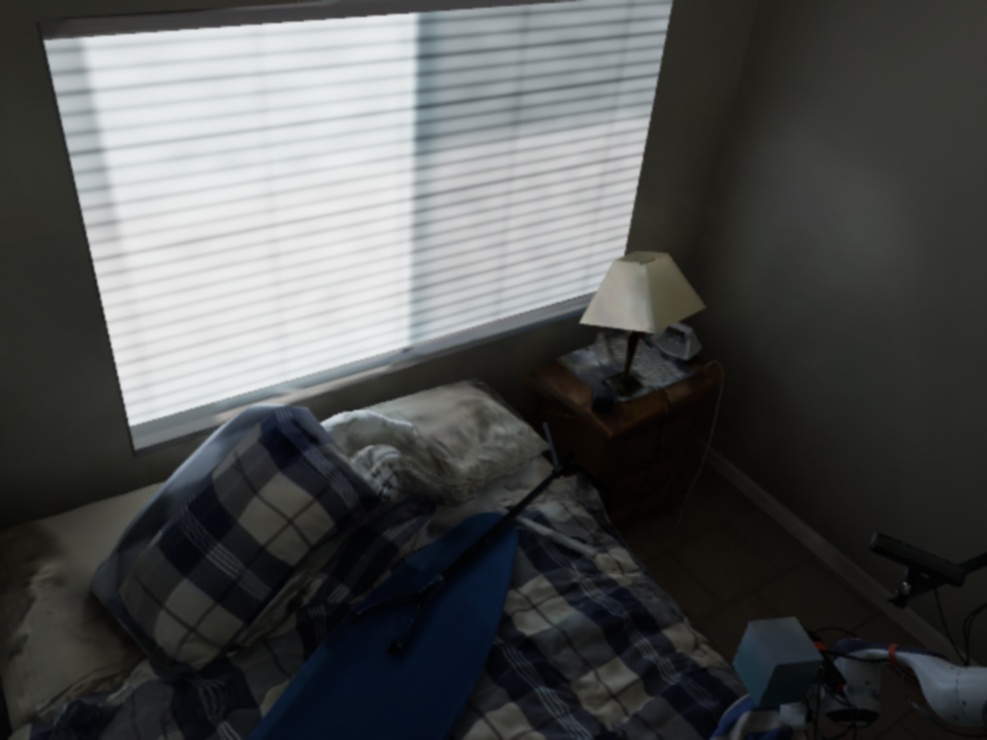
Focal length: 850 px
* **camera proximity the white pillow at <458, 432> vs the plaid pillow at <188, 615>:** plaid pillow
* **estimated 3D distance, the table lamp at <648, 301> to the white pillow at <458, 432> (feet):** 2
